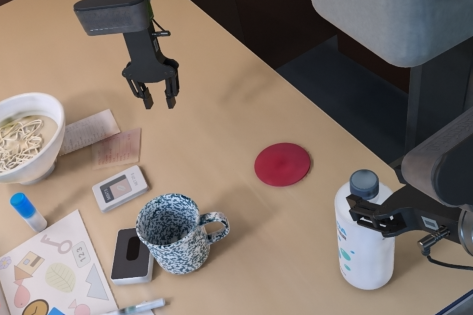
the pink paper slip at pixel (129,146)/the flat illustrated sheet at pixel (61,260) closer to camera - the flat illustrated sheet
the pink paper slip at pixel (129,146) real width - 0.09 m
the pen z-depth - 0.72 m
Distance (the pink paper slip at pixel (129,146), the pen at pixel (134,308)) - 0.33 m
